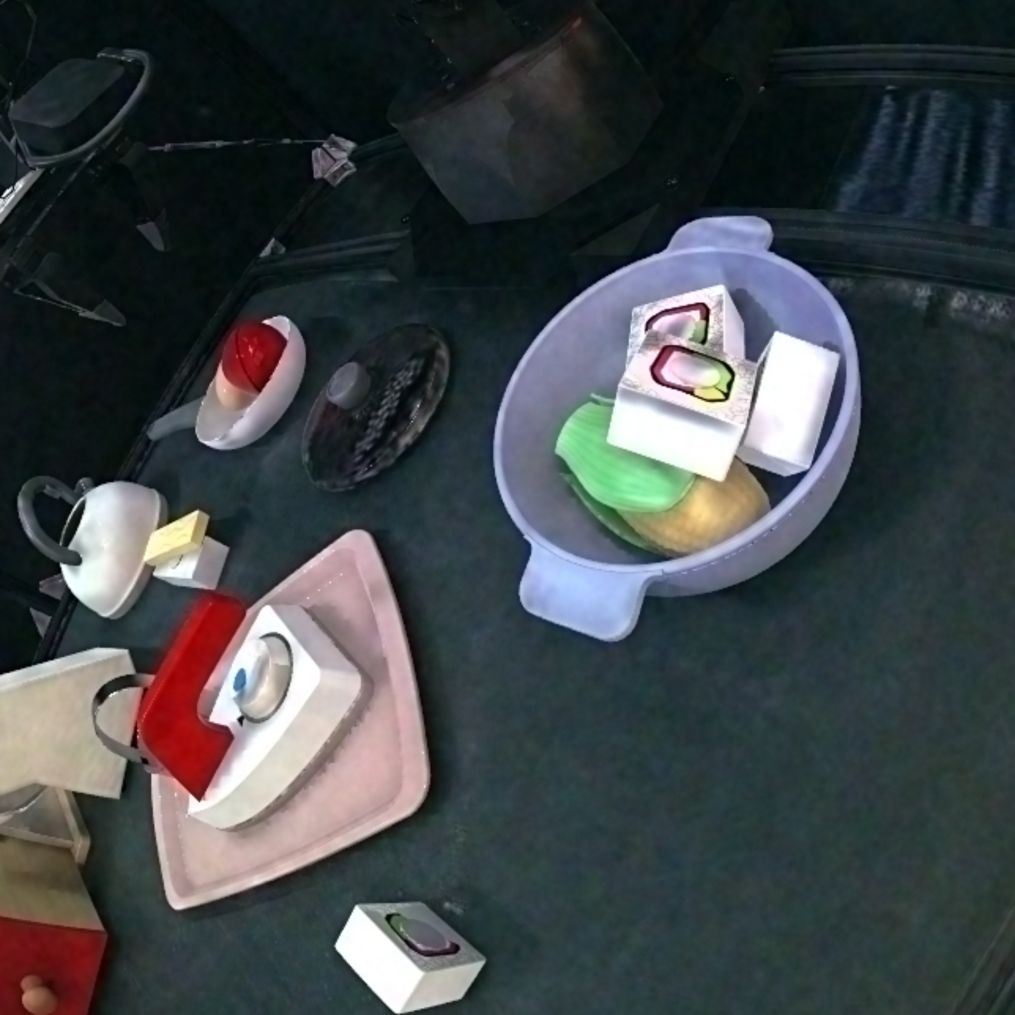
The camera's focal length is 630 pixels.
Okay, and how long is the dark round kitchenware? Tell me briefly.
Around 11.4 centimetres, longest side.
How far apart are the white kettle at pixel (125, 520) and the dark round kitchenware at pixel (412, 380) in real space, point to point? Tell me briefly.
roughly 29.4 centimetres
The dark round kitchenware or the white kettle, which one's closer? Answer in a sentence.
Pretty sure it's the dark round kitchenware.
